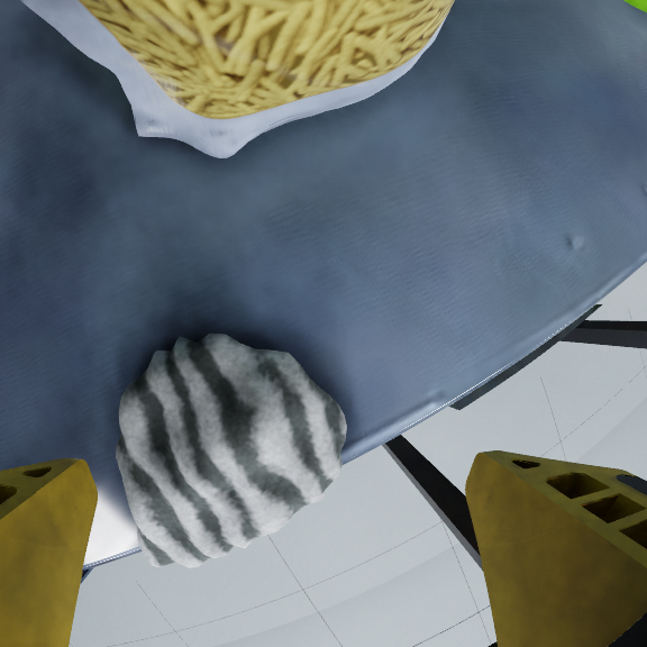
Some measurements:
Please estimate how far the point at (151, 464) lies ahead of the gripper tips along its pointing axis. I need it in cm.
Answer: About 3.6 cm.
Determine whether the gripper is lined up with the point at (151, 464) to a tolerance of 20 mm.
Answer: no
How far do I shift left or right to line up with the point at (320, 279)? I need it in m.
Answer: My estimate is 0.016 m right.
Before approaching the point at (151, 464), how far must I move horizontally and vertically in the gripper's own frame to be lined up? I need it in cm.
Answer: It's 4.5 cm left and 3.1 cm down in the gripper's frame.
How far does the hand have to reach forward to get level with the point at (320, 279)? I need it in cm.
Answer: It's 8.4 cm.
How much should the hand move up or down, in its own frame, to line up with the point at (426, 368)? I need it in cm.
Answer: Go 1.0 cm down.
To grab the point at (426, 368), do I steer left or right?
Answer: Right, as far as I can tell.
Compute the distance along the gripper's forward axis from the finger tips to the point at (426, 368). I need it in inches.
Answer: Around 2.7 in forward.
